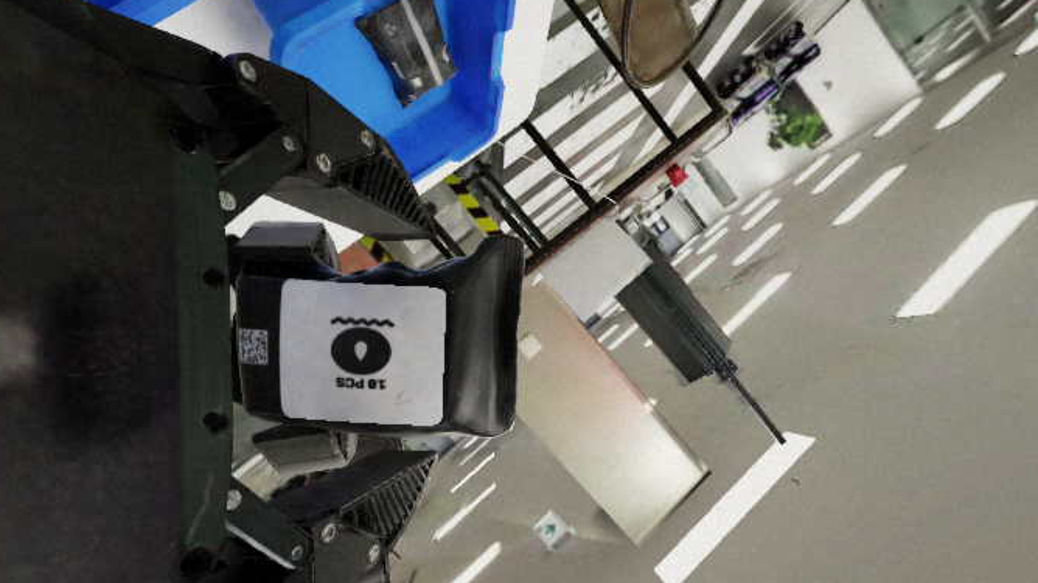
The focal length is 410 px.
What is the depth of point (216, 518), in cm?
6.8
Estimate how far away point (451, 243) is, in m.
1.359
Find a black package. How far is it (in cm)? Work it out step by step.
Location: (409, 34)
Edges: (380, 63), (441, 29)
Size in pixels = sqrt((441 - 380)^2 + (63 - 29)^2) = 70 px
Real size ≈ 7.6 cm
Distance = focal length * real size / size in pixels = 410 * 7.6 / 70 = 44.5 cm
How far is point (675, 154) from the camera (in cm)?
154.7
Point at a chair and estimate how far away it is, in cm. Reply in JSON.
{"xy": [661, 44], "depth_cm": 132.3}
